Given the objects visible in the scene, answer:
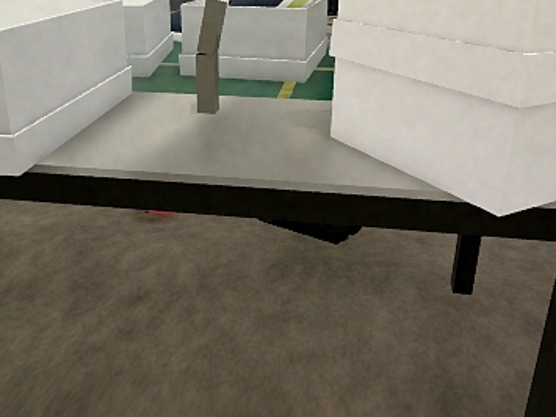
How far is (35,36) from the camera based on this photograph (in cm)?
51.1

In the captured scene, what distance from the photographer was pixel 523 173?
0.443 metres

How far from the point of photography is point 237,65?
100.5 cm

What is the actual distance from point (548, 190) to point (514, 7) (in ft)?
0.495

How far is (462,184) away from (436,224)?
0.299m

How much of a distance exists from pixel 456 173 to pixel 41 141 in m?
0.370

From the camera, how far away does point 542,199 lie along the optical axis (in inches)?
18.45

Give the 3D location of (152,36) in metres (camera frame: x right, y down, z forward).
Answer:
(-0.233, -0.320, 1.059)

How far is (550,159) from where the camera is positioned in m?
0.454

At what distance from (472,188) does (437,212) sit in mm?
296

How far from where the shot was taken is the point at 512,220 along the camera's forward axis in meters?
0.748

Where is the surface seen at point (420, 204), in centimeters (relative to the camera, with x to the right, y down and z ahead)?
(18.2, -0.6, 75.4)

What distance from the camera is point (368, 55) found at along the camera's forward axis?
1.748 feet

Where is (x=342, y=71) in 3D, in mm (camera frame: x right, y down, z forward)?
(64, -138, 579)

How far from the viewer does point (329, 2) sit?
170.0cm

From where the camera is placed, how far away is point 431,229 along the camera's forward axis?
767mm

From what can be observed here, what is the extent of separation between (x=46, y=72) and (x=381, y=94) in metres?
0.316
